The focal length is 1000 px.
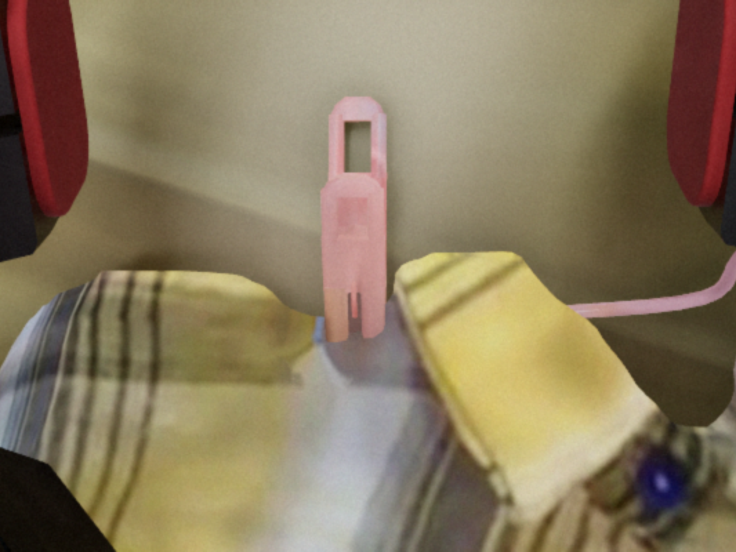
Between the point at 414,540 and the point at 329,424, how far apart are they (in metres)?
0.04

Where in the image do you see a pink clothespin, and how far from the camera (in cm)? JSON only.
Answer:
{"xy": [365, 304], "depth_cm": 23.7}

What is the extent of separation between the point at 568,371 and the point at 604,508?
3.3 centimetres

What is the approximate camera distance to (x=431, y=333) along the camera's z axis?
23.5 centimetres

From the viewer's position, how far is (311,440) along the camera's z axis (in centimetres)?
24.1

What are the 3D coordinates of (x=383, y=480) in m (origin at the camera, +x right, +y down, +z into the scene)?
(0.004, 0.049, 0.239)

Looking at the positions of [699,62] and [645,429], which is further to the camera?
[645,429]

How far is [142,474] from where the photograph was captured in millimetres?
243

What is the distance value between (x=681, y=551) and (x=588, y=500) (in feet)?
0.08

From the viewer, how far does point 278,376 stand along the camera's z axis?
0.788ft

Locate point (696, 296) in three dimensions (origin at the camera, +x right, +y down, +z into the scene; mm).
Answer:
(80, 5, 248)

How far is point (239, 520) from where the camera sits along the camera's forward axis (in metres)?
0.24

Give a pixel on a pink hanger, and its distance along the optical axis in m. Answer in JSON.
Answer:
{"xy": [674, 304], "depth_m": 0.247}

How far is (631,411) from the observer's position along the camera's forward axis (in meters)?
0.24

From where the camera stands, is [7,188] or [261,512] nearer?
[7,188]

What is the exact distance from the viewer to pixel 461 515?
24.1cm

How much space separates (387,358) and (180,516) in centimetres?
6.4

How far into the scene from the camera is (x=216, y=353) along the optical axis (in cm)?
23.9
